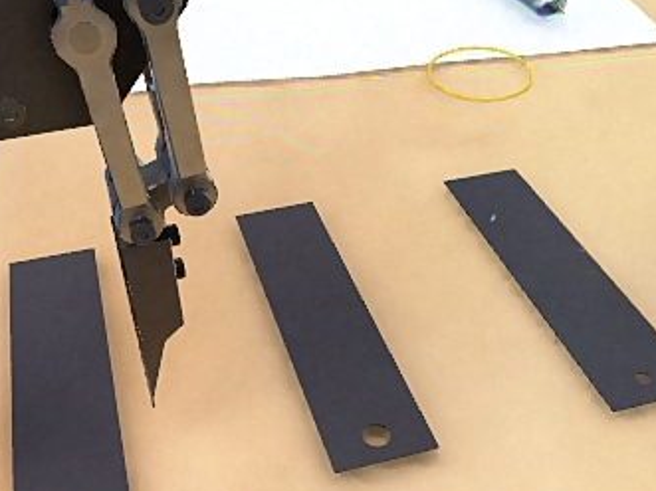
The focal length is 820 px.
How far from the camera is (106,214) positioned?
1.069 feet

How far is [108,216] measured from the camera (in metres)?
0.33

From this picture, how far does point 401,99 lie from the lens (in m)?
0.40

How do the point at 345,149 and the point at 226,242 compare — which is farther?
the point at 345,149

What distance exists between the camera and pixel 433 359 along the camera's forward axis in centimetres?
26.2

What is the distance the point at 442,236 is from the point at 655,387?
96 mm

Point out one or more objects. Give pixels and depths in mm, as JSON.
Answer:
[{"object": "black tag", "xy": [74, 400], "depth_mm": 242}]

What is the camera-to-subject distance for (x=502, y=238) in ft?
1.01

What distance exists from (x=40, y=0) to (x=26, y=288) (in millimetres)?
163

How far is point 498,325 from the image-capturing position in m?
0.28

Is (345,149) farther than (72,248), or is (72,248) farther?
(345,149)

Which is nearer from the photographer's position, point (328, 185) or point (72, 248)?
point (72, 248)

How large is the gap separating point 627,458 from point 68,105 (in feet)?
0.58

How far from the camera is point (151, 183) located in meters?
0.18

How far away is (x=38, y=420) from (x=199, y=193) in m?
0.11

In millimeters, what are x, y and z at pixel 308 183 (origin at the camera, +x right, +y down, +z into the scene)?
(-8, -25, 343)

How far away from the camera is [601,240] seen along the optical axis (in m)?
0.31

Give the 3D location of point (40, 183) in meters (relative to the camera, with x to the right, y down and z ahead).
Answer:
(-0.121, -0.026, 0.344)
